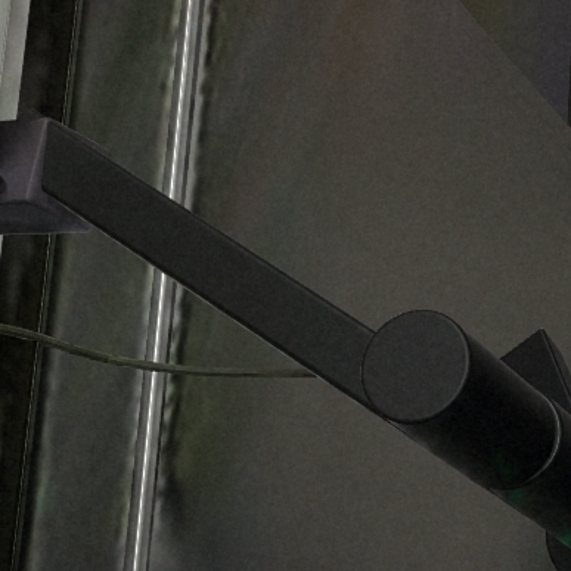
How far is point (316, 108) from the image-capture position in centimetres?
152.2

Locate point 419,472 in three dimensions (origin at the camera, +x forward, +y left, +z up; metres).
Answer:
(1.634, -0.077, -0.107)

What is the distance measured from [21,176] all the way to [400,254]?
74.8 cm

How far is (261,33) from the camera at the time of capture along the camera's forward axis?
1465 mm

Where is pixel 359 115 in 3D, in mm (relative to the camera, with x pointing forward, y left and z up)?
(1575, -41, 94)

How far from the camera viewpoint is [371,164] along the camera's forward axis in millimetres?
1588

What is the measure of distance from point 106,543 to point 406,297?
0.39m

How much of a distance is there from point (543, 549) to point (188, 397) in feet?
1.70

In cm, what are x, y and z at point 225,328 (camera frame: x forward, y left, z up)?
(140.6, 3.0, -2.1)

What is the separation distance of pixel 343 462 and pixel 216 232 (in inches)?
26.90

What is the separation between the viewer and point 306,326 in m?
0.83

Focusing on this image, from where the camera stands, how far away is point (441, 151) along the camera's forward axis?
1.69m

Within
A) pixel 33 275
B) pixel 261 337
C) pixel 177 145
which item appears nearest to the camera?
pixel 261 337

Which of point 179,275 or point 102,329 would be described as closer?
point 179,275

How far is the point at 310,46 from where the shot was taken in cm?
152.0

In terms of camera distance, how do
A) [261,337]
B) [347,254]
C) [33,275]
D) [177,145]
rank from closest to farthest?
[261,337], [33,275], [177,145], [347,254]

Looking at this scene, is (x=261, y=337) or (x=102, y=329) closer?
(x=261, y=337)

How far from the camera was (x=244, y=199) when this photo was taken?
143.4 cm

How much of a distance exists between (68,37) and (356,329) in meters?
0.49

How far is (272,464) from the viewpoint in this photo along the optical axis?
1446 millimetres

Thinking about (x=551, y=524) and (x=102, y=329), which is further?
(x=102, y=329)

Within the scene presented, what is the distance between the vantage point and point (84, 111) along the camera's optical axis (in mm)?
1291

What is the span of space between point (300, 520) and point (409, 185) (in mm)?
254
